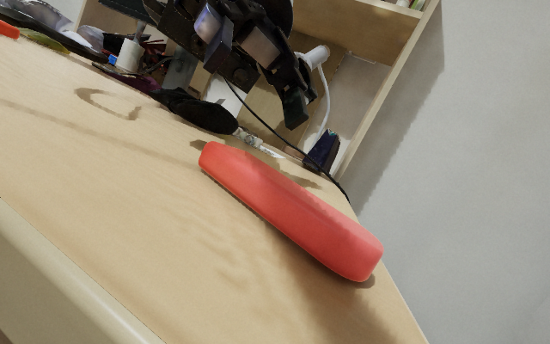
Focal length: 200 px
[request] depth of the purple cloth at column 143, row 85
[reply] 48.6 cm
[request] Estimate depth: the spot at column 356, row 189.
[reply] 77.6 cm
[request] Tell me the distance from the viewpoint to the black pouch at column 180, row 106.
[reply] 29.9 cm
[request] What depth does the camera see the white desk lamp at column 309, row 58 at?
[reply] 63.0 cm
[request] The spot at column 400, row 329: less than 9.6 cm from camera? (Y/N)
[reply] Y
[request] What is the depth value of the spot at column 336, row 131?
[reply] 78.9 cm
